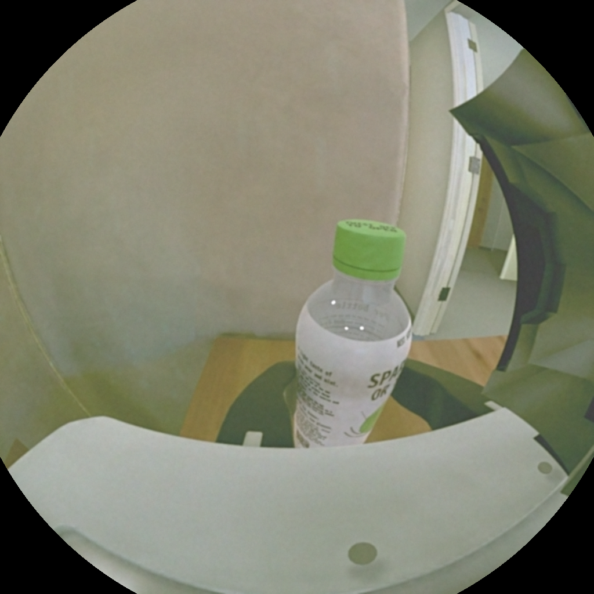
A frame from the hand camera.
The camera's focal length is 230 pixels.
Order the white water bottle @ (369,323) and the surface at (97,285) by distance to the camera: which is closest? white water bottle @ (369,323)
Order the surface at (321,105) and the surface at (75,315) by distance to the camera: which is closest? surface at (321,105)
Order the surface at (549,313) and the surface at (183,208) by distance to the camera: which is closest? surface at (549,313)
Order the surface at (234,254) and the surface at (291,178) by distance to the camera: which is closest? surface at (291,178)
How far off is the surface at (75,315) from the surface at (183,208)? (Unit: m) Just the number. 0.400
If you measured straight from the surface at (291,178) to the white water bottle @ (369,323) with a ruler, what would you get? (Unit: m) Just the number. 0.252
